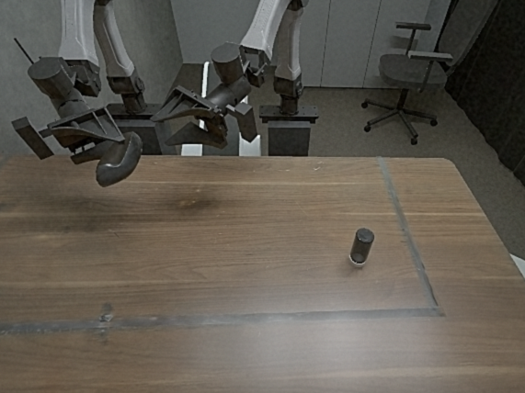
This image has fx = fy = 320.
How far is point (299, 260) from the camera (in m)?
0.686
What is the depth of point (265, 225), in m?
0.751
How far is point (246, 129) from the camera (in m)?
0.649
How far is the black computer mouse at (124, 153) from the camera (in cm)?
59.4
